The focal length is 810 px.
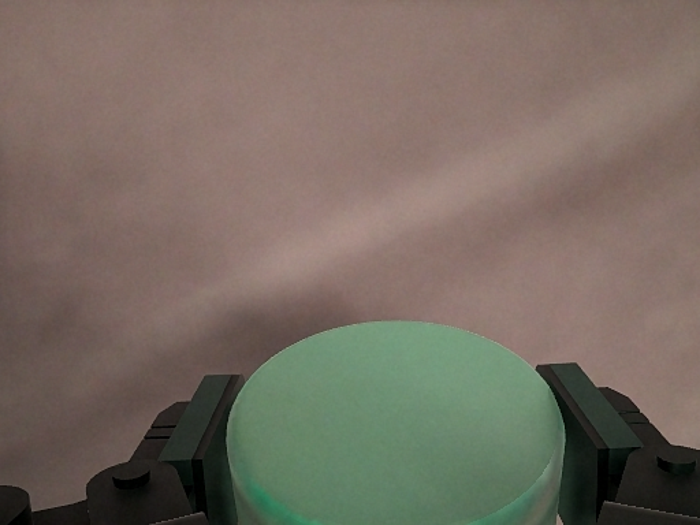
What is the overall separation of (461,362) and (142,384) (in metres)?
0.10

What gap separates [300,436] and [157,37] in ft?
0.33

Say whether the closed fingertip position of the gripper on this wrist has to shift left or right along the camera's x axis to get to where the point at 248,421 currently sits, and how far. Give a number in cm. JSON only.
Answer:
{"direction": "left", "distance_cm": 2.5}

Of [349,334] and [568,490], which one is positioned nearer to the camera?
[568,490]

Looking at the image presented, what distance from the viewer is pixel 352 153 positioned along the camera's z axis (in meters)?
0.20

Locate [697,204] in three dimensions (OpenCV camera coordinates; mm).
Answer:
(96, -16, 223)

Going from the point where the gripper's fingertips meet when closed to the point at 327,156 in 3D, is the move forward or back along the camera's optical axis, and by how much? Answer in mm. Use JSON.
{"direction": "forward", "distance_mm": 49}

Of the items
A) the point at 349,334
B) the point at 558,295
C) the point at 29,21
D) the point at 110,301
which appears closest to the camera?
the point at 349,334

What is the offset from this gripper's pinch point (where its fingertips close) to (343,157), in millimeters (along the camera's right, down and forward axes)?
(-9, -56, 50)

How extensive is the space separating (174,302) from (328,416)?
8.5 cm

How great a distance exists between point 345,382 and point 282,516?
0.03 m

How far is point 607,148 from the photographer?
0.21m

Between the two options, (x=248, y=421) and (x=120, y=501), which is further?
(x=248, y=421)

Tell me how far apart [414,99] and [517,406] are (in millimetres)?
92

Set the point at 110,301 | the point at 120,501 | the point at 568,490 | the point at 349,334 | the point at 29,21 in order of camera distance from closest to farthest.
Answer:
the point at 120,501 → the point at 568,490 → the point at 349,334 → the point at 29,21 → the point at 110,301

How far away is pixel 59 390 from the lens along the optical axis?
0.683ft

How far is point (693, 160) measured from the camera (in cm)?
21.7

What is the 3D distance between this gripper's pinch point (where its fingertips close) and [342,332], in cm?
1.9

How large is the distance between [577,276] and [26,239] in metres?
0.14

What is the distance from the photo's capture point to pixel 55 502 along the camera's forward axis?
0.729ft

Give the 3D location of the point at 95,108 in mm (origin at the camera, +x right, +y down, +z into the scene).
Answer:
(-59, -35, 185)

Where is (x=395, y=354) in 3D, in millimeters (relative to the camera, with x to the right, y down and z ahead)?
(8, 17, 147)

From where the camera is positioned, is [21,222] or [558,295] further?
[558,295]

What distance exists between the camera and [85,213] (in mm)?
194

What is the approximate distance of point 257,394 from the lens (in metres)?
0.14

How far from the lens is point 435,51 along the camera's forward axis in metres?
0.19

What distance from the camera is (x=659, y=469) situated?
0.342ft
